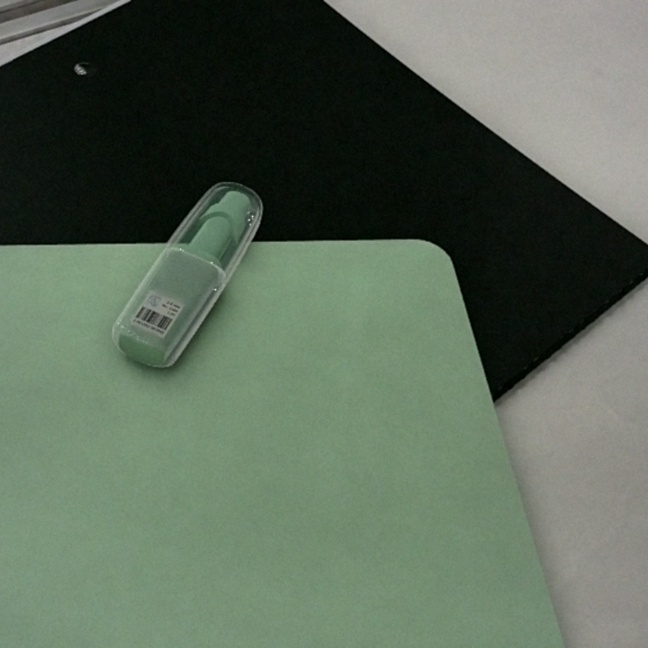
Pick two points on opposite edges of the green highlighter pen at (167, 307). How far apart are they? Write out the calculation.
True size ≈ 2.5 cm
Edges: (137, 287), (197, 327)
Apparent size = √((197 - 137)² + (327 - 287)²) = 72 px
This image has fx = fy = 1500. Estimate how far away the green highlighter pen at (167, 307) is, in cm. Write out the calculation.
Depth = focal length · true size / apparent size = 1500 · 2.5 / 72 = 52.1 cm
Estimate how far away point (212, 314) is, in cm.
53.6
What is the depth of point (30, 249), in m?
0.544
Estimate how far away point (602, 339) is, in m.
0.562
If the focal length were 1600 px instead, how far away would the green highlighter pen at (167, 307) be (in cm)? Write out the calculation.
Depth = focal length · true size / apparent size = 1600 · 2.5 / 72 = 55.6 cm
